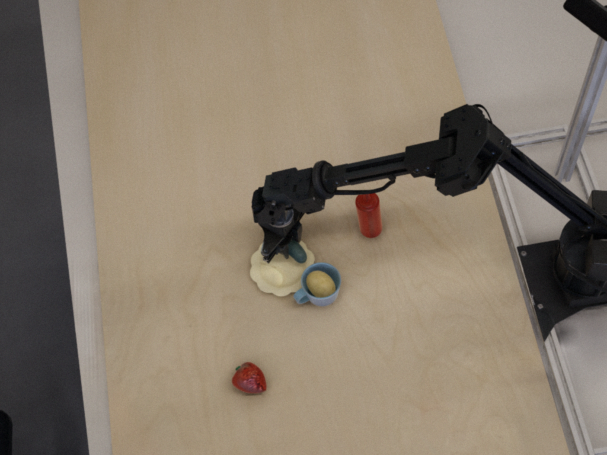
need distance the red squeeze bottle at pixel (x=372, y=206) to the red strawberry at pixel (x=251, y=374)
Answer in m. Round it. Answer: ~0.3 metres.
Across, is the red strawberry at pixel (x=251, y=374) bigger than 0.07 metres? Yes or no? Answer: No.
